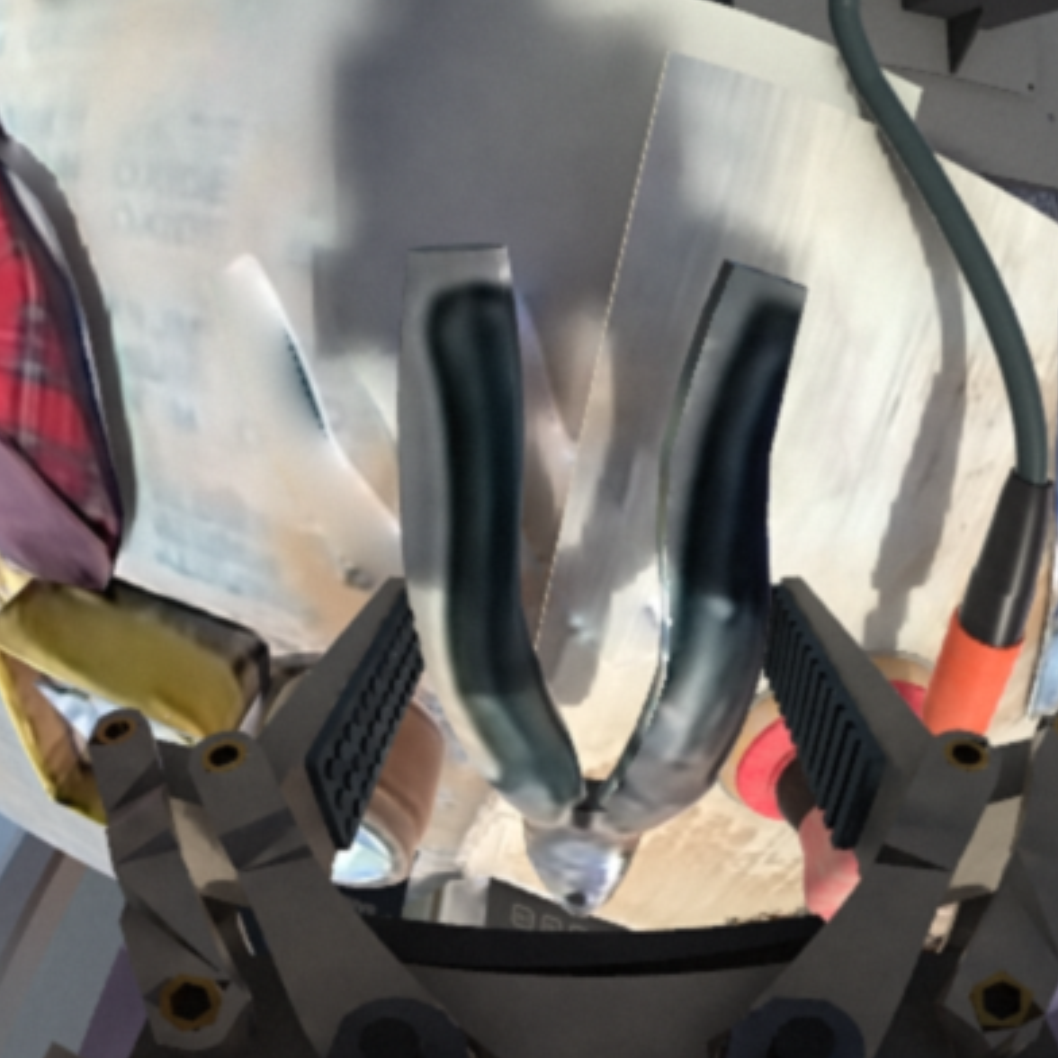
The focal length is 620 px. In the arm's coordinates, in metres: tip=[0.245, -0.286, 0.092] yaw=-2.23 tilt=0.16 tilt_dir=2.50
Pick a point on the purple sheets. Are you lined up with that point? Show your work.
Purple sheets: at (33, 546)
Spot straight below the gripper: (593, 456)
Offset right in the picture ≈ -0.252 m
Offset up in the picture ≈ -0.031 m
Picture right, in the arm's axes = (cos(yaw), sin(yaw)) = (cos(-2.23), sin(-2.23)) = (-0.612, -0.790)
Picture up, in the arm's axes = (-sin(yaw), cos(yaw)) = (0.790, -0.612)
Move = offset right * picture right + offset up * picture up = -0.252 * (-0.612, -0.790) + (-0.031) * (0.790, -0.612) = (0.130, 0.218) m
Goal = tip + move = (0.245, -0.286) + (0.130, 0.218) = (0.375, -0.068) m
Distance to move = sqrt(0.130^2 + 0.218^2) = 0.254 m
Lined up (within 0.02 m)? 0.254 >= 0.02, so no
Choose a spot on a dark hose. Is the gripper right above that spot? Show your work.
Dark hose: at (932, 190)
Spot straight below the gripper: (593, 456)
Offset right in the picture ≈ 0.094 m
Offset up in the picture ≈ 0.092 m
Picture right, in the arm's axes = (cos(yaw), sin(yaw)) = (cos(-2.23), sin(-2.23)) = (-0.612, -0.790)
Picture up, in the arm's axes = (-sin(yaw), cos(yaw)) = (0.790, -0.612)
Move = offset right * picture right + offset up * picture up = 0.094 * (-0.612, -0.790) + 0.092 * (0.790, -0.612) = (0.015, -0.131) m
Goal = tip + move = (0.245, -0.286) + (0.015, -0.131) = (0.260, -0.417) m
Distance to move = sqrt(0.015^2 + (-0.131)^2) = 0.132 m
Lined up (within 0.02 m)? 0.132 >= 0.02, so no
